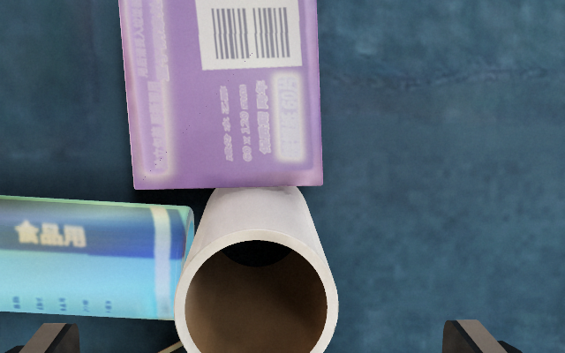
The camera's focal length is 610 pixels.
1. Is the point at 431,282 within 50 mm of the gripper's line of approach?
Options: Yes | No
No
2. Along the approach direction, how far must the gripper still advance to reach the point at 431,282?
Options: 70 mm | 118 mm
118 mm
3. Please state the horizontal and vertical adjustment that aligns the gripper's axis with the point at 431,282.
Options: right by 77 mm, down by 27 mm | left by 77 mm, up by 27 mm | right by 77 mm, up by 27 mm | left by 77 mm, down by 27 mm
right by 77 mm, down by 27 mm
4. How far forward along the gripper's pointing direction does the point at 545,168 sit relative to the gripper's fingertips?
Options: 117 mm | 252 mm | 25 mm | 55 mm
117 mm
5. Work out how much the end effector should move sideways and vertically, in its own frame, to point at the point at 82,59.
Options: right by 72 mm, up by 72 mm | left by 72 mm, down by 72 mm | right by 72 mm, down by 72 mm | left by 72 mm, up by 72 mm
left by 72 mm, up by 72 mm
